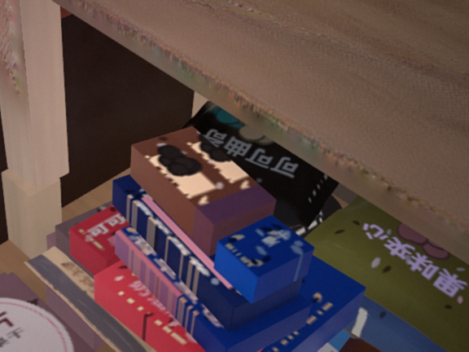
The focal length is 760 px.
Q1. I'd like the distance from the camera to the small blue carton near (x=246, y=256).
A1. 47.2 centimetres

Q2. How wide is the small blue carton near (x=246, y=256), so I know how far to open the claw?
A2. 5.6 centimetres

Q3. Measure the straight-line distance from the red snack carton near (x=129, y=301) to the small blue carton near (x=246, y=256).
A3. 11.5 centimetres

